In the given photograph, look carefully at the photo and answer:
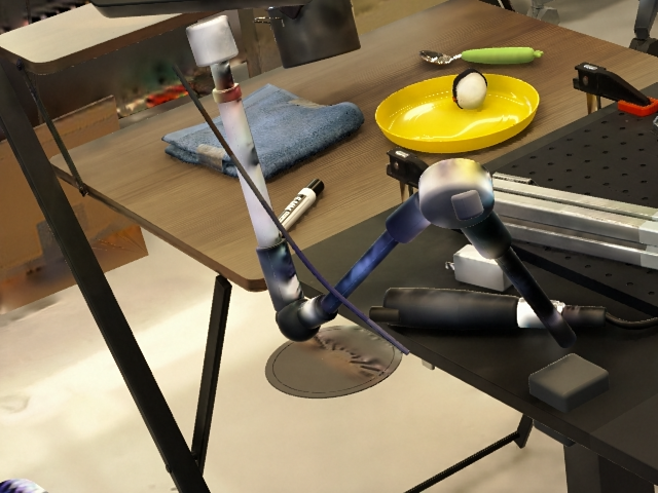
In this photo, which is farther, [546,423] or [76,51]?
[76,51]

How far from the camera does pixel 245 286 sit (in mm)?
1772

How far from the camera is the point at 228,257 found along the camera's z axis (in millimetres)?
1811

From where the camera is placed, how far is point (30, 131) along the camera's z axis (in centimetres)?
207.2

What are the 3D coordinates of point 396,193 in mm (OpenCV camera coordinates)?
(71, -55, 1885)

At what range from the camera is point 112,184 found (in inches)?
79.01

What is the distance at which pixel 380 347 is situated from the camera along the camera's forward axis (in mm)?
2983

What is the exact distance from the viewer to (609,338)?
1511 millimetres

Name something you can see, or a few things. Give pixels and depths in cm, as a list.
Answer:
- long black cylinder (514, 310): 152.2 cm
- steel pot (336, 37): 193.8 cm
- green handled spoon (488, 58): 214.9 cm
- yellow plate (514, 106): 203.0 cm

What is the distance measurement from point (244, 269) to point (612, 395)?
0.476 metres

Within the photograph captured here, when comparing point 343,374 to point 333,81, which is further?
point 343,374

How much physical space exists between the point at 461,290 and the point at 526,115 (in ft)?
1.645

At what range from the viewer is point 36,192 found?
6.754ft

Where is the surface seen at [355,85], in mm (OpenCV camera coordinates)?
(31, -193, 2160)

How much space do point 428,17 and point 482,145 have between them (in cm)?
43.3

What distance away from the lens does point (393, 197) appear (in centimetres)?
187.8

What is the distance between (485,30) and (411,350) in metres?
0.799

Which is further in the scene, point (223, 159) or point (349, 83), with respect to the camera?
point (349, 83)
